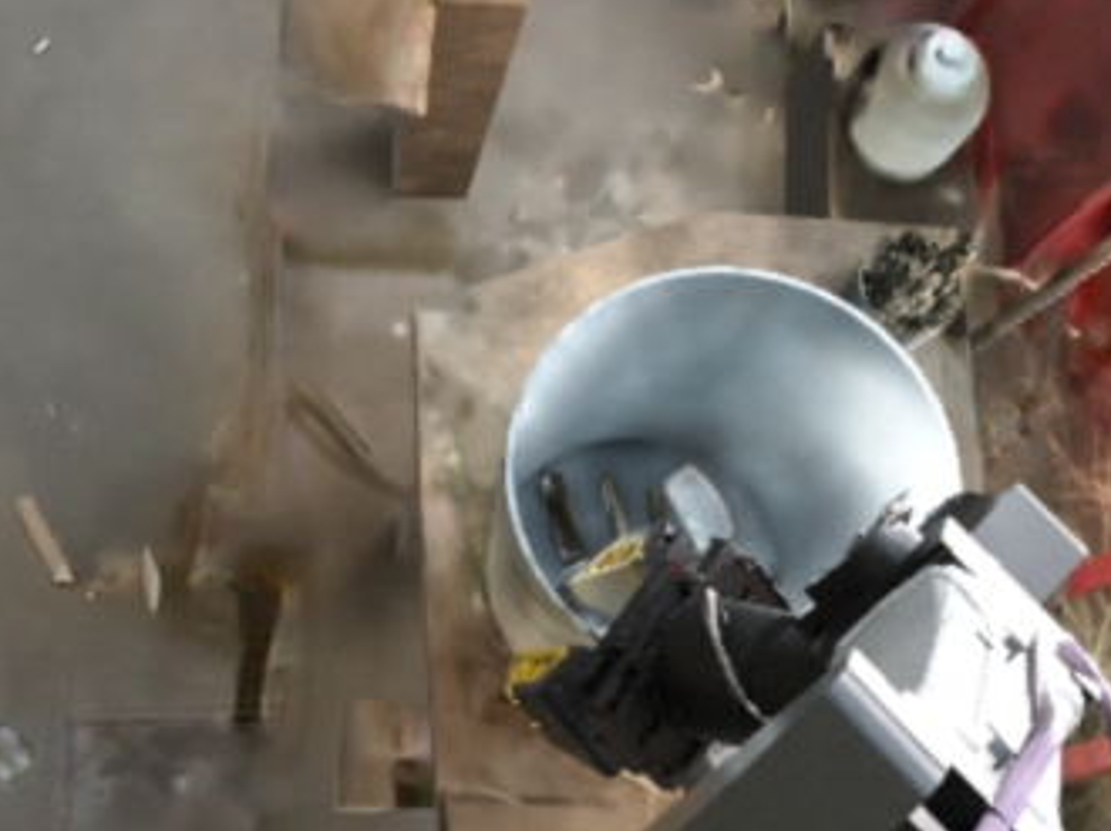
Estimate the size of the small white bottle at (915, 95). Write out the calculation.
Real size ≈ 12.6 cm
Endpoints: (857, 154), (969, 42)
Apparent size = sqrt((969 - 857)^2 + (154 - 42)^2) = 158 px
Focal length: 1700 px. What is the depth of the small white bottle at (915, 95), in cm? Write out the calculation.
Depth = focal length * real size / apparent size = 1700 * 12.6 / 158 = 135.6 cm
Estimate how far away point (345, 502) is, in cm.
143.0
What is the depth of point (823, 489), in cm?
95.5
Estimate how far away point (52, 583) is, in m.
1.385
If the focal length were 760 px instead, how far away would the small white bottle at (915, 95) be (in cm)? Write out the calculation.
Depth = focal length * real size / apparent size = 760 * 12.6 / 158 = 60.6 cm
